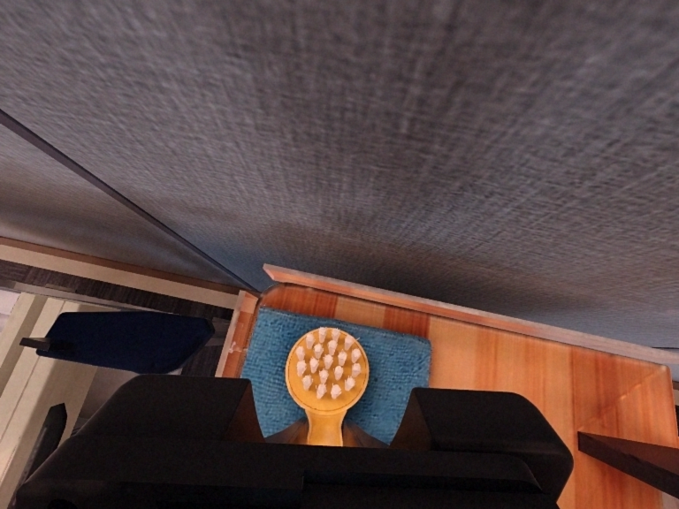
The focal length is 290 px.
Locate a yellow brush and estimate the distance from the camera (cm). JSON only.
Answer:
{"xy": [334, 387], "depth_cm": 12.2}

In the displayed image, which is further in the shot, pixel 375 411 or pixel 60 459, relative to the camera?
pixel 375 411

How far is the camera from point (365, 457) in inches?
1.36

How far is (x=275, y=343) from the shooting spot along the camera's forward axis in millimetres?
167

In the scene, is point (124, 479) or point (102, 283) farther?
point (102, 283)

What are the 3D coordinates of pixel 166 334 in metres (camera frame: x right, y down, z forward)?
(-0.102, 0.047, 0.169)

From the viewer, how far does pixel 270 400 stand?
0.158m

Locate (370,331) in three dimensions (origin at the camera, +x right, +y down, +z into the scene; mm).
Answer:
(18, 46, 171)

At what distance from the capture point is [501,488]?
1.33 inches

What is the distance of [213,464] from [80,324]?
0.635ft

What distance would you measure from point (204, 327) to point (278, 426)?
71mm

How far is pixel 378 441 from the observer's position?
9.7cm

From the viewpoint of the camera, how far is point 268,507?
35mm

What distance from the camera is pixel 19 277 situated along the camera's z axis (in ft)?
2.243

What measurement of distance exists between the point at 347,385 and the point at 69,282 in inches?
33.81

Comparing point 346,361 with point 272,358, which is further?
point 272,358

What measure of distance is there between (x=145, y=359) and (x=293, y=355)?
9.2 centimetres

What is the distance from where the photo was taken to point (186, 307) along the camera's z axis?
68.2 cm
